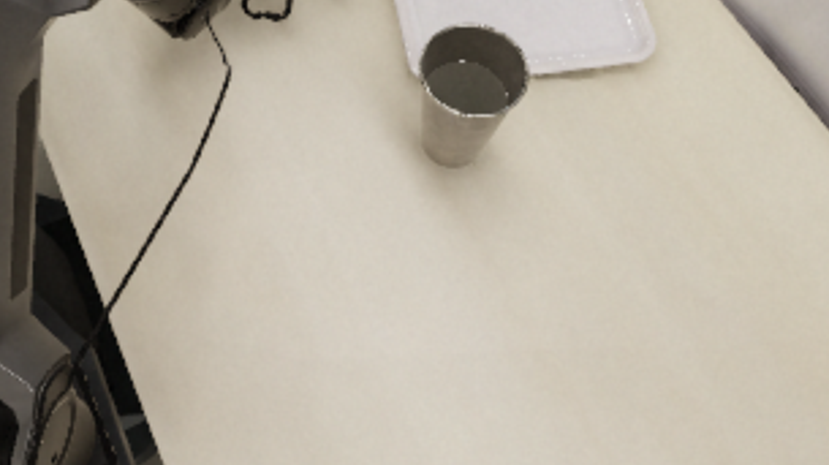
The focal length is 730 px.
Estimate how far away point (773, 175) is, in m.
0.70
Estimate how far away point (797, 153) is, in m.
0.71
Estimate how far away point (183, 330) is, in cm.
60.4
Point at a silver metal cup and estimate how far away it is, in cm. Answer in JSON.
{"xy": [485, 69], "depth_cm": 63.2}
